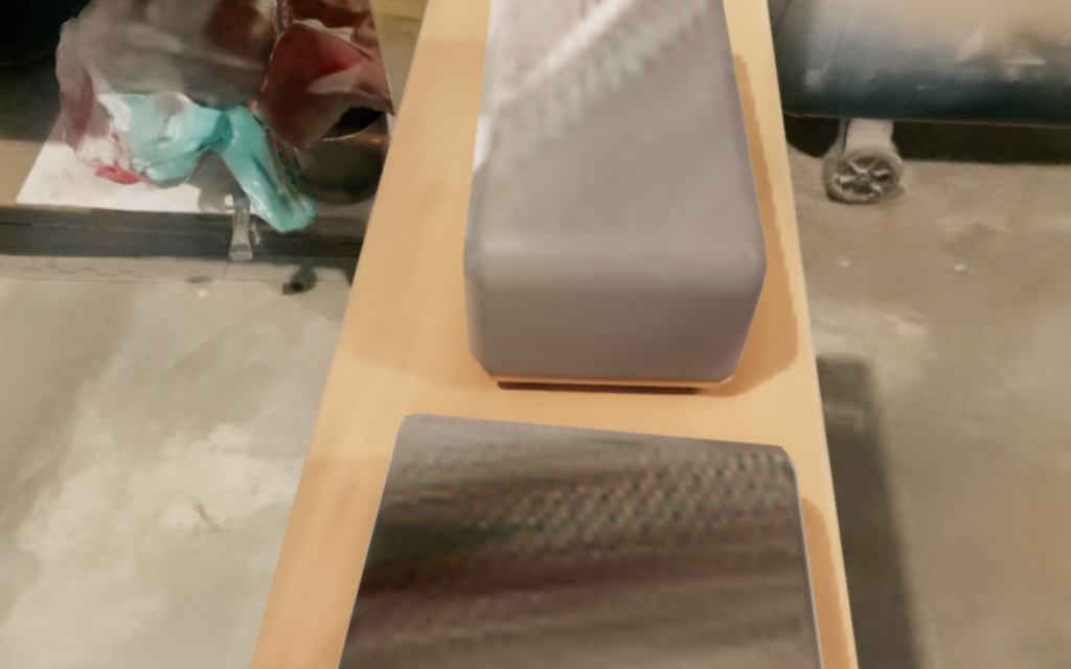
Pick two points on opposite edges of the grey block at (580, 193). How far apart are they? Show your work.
Real size ≈ 6.8 cm
Edges: (469, 193), (756, 193)
Apparent size = 756 - 469 = 287 px
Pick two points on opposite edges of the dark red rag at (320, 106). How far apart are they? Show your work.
Real size ≈ 15.5 cm
Edges: (299, 150), (353, 43)
Apparent size = sqrt((353 - 299)^2 + (150 - 43)^2) = 120 px
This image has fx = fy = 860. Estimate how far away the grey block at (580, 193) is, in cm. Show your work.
Distance = focal length * real size / apparent size = 860 * 6.8 / 287 = 20.4 cm
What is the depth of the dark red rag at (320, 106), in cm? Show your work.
Distance = focal length * real size / apparent size = 860 * 15.5 / 120 = 111.1 cm
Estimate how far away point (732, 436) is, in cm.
22.3
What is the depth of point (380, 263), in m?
0.256
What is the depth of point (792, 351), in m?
0.239
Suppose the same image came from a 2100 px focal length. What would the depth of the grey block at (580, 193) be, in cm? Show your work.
Distance = focal length * real size / apparent size = 2100 * 6.8 / 287 = 49.8 cm
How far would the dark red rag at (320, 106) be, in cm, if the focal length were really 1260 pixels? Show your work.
Distance = focal length * real size / apparent size = 1260 * 15.5 / 120 = 162.8 cm
